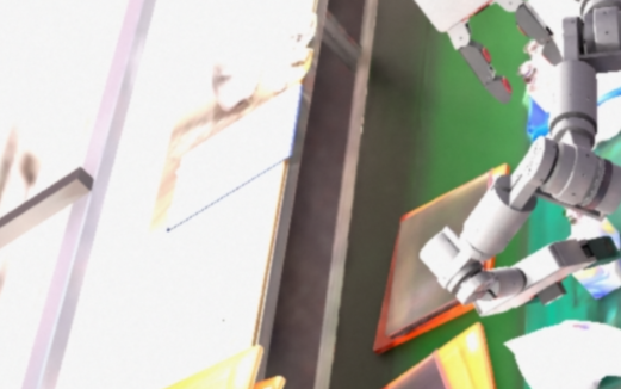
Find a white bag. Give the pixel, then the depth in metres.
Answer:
(553, 365), 3.901 metres

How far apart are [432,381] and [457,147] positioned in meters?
0.753

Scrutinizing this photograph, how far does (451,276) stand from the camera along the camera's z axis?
376.8cm

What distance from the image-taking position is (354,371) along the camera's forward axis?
183.78 inches

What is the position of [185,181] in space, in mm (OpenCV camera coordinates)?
(-233, -23, 4543)

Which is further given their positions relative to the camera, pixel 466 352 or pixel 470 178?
pixel 470 178

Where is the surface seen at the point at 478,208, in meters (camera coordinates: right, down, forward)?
(0.254, 0.021, 3.695)

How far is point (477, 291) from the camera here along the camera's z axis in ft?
12.392

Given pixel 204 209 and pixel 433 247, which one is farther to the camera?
pixel 204 209

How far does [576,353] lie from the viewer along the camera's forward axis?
3902 millimetres

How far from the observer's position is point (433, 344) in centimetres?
454.4

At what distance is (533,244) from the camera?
14.899 ft

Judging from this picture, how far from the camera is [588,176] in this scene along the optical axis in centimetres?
359.1

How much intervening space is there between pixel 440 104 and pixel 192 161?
0.791m

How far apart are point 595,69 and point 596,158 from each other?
0.245m

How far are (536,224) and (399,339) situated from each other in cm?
33.7

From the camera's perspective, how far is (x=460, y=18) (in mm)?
4757

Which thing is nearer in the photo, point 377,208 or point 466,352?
point 466,352
